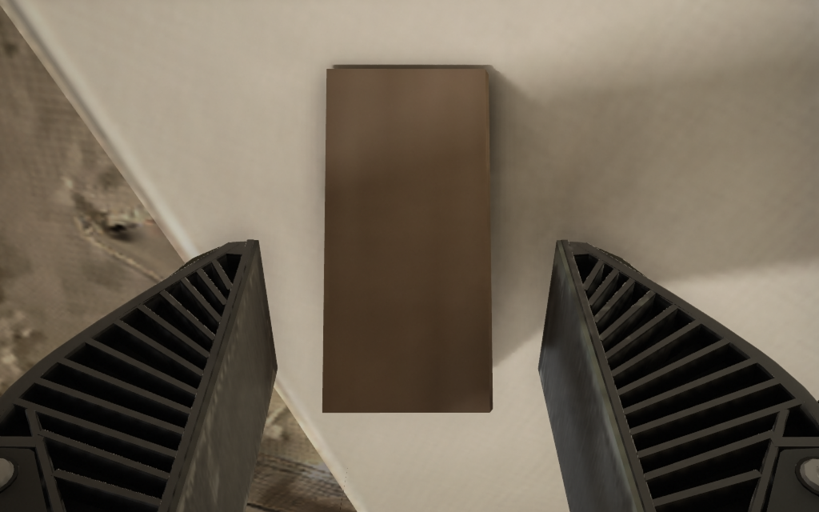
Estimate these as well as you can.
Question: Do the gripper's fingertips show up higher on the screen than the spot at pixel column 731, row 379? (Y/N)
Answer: Y

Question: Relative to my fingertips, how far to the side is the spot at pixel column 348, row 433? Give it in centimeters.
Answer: 1.3 centimeters left

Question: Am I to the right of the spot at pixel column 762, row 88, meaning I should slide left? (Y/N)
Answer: N

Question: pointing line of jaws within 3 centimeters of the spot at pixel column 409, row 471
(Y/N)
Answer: N

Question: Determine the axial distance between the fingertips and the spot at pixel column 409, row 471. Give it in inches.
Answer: 0.7 inches

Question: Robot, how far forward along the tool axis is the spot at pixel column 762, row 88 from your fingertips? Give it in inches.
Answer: 0.4 inches

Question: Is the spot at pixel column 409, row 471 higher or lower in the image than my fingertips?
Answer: lower

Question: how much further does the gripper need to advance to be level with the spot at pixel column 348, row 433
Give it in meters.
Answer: 0.017 meters

